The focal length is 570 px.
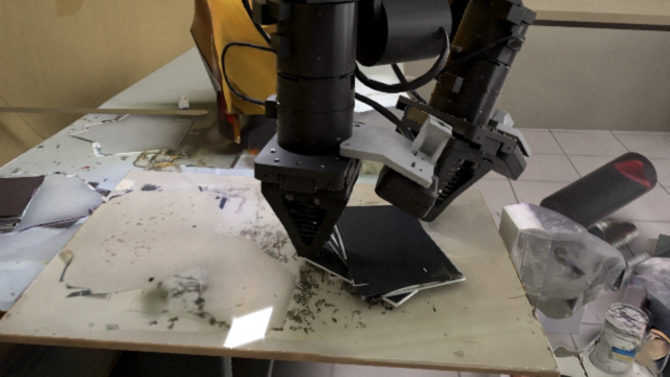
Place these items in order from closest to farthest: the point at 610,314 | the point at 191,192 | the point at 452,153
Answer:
the point at 452,153 → the point at 191,192 → the point at 610,314

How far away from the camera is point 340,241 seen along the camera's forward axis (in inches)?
19.18

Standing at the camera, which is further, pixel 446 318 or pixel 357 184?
pixel 357 184

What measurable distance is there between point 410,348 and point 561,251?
0.97 m

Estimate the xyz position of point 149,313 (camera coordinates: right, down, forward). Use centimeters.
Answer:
(-13.3, 9.0, 41.0)

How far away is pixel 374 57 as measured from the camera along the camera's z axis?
41.6 cm

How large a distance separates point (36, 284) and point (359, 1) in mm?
321

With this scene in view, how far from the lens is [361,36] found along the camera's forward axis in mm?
413

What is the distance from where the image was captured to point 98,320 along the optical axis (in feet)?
1.32

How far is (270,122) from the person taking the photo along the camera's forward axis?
71.8 cm

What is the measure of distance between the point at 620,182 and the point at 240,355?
1270mm

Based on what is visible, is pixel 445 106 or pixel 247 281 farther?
pixel 445 106

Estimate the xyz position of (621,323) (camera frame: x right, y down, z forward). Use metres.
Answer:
(0.678, 0.318, 1.357)

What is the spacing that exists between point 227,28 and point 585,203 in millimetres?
1050

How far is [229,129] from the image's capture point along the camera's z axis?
27.71 inches

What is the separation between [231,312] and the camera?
1.360 feet

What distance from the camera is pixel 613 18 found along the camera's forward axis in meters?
1.68

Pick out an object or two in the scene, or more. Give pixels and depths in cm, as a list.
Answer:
- black rectangular panels (410, 252): 47.3 cm
- can (626, 342): 136.7 cm
